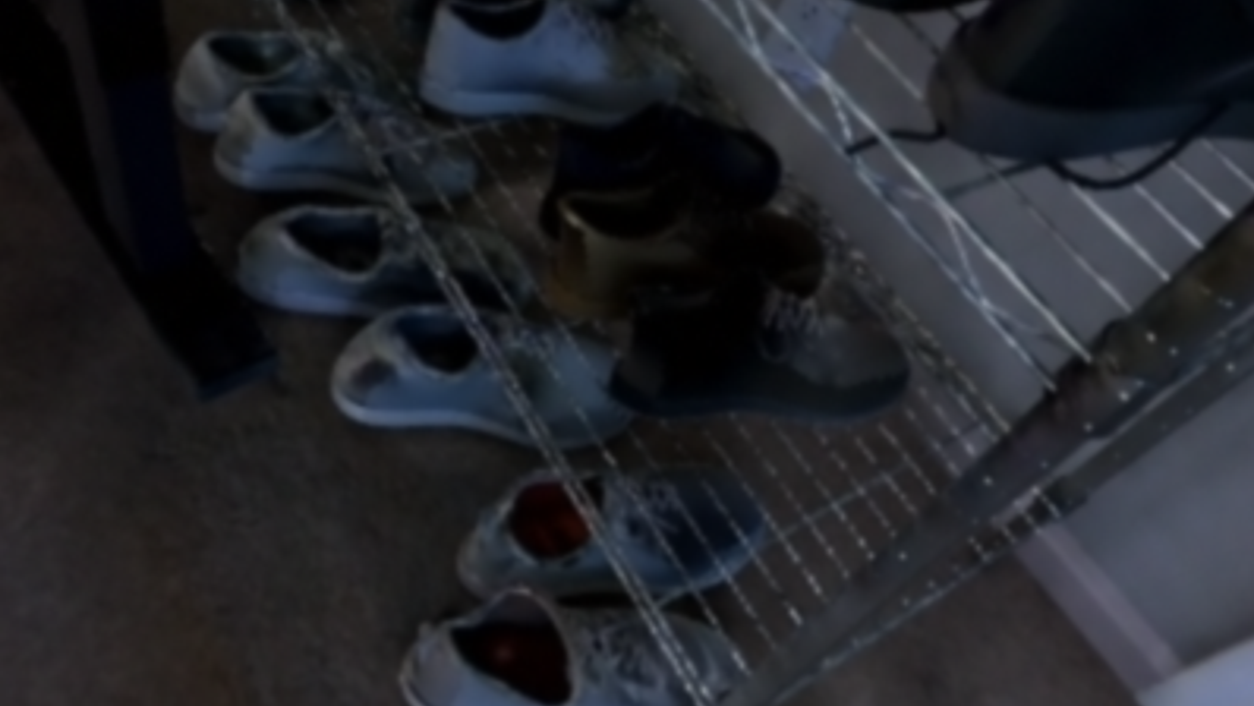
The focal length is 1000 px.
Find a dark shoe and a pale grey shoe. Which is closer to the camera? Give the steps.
Dark shoe: pixel (704, 329), depth ≈ 82.8 cm
Pale grey shoe: pixel (524, 42), depth ≈ 93.2 cm
Depths: 82.8 < 93.2
Closer: dark shoe
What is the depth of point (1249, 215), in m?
0.292
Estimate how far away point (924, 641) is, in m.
0.920
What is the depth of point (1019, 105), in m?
0.379
